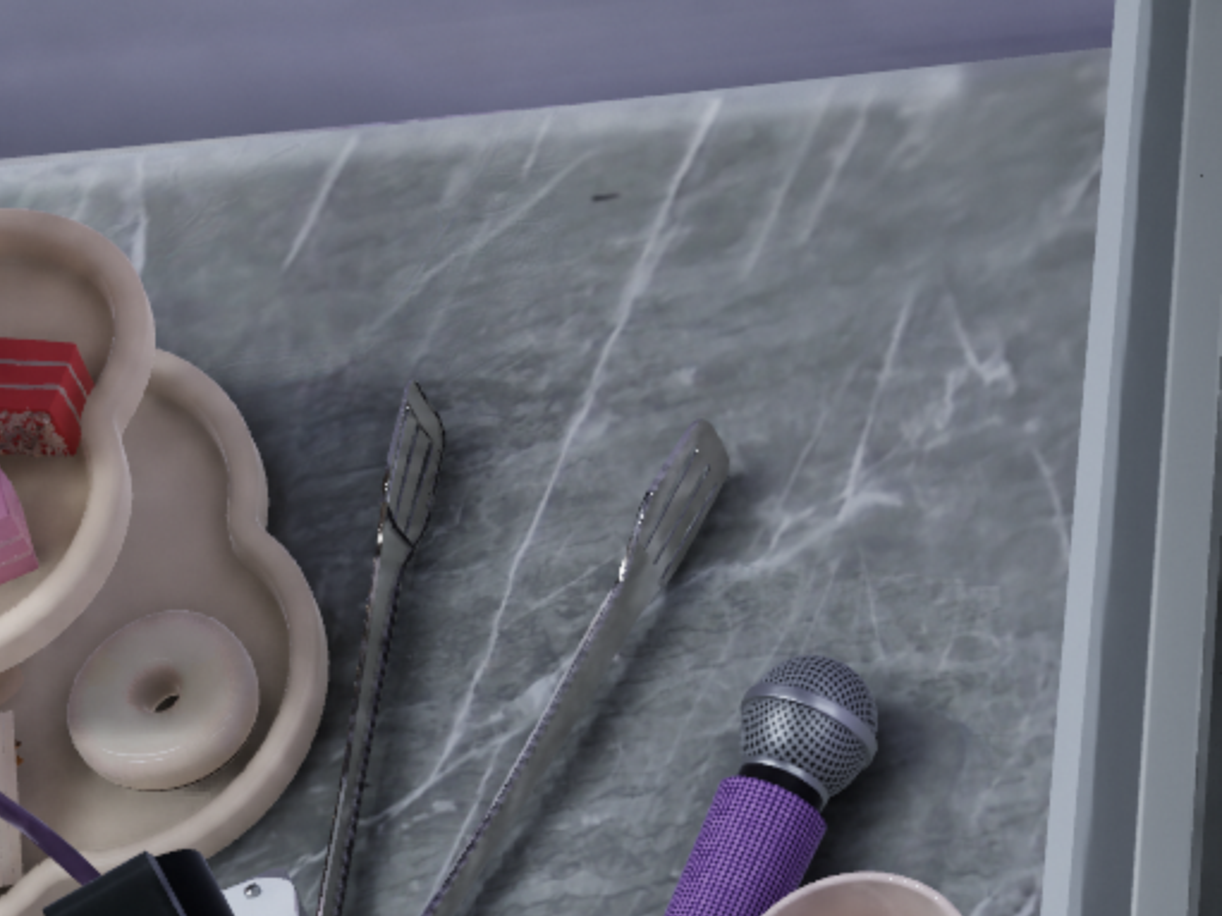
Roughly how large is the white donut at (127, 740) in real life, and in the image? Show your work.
True span ≈ 7.3 cm
Edge pixels: (76, 747), (250, 660)
Apparent span = sqrt((250 - 76)^2 + (747 - 660)^2) = 195 px
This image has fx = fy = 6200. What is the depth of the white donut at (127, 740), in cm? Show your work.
Distance from the camera = focal length * true span / apparent span = 6200 * 7.3 / 195 = 232.1 cm
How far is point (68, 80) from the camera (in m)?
2.543
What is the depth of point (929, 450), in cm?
229.0
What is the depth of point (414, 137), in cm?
245.5
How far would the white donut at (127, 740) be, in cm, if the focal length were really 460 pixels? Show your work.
Distance from the camera = focal length * true span / apparent span = 460 * 7.3 / 195 = 17.2 cm
